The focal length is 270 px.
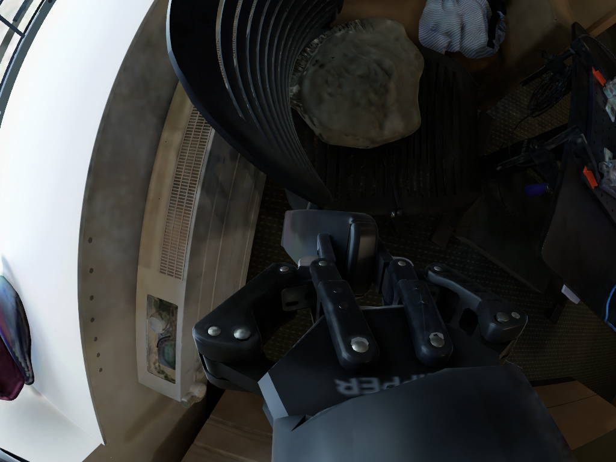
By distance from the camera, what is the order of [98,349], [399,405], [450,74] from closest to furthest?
[399,405] → [98,349] → [450,74]

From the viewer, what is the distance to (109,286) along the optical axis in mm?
378

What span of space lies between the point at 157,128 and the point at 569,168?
2.380ft

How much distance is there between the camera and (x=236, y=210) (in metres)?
0.653

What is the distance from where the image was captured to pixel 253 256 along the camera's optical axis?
1005mm

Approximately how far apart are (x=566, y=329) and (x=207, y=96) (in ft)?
5.877

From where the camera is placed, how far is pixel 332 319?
84 mm

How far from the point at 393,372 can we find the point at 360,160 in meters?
0.554

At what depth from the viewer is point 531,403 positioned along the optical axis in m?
0.030

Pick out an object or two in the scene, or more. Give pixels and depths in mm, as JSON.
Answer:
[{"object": "black chair", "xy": [199, 59], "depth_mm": 170}]

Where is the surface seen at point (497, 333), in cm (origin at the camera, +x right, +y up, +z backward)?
(7.3, -4.0, -8.0)

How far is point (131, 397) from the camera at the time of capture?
0.440 m

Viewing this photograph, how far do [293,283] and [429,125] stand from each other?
1.886 feet

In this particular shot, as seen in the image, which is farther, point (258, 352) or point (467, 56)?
point (467, 56)

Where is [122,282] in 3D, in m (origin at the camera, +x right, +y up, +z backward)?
(-0.350, -0.097, -0.414)

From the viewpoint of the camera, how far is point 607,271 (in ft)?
0.880

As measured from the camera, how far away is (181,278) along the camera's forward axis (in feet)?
1.471

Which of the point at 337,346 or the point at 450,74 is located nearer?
the point at 337,346
